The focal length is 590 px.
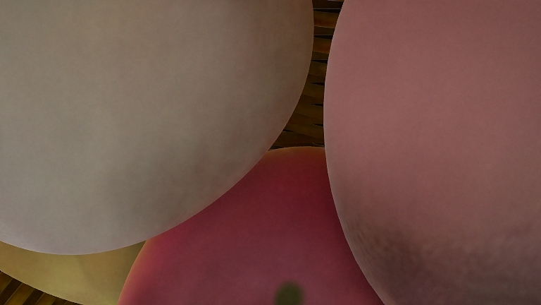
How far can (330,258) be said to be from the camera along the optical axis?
0.097m

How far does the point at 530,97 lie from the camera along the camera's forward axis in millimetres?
49

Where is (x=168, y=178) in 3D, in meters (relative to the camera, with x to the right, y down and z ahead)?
(-0.015, 0.004, 0.084)

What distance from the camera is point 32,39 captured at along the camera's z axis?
7.2 centimetres

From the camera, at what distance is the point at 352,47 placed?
0.220 ft

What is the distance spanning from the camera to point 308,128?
0.490 feet

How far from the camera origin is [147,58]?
73 millimetres

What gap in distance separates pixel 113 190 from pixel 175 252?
3.1 centimetres

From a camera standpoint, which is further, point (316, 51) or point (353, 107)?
point (316, 51)

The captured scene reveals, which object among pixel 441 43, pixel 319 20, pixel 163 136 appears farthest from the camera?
pixel 319 20

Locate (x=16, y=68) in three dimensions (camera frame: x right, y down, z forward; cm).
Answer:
(-3.2, -1.0, 7.3)

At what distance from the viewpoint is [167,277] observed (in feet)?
0.350

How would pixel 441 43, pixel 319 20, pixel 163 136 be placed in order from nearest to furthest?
pixel 441 43
pixel 163 136
pixel 319 20

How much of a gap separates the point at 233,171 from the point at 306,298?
24mm

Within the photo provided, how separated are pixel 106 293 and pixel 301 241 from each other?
0.074 metres

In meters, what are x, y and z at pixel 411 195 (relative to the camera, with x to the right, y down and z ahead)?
(0.014, 0.004, 0.059)

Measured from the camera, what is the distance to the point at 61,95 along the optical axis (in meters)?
0.073

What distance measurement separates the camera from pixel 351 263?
0.317 ft

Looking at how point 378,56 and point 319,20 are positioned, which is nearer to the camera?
point 378,56

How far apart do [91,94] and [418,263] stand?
4.4 cm

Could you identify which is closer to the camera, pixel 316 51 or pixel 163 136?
pixel 163 136

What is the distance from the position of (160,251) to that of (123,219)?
27 mm
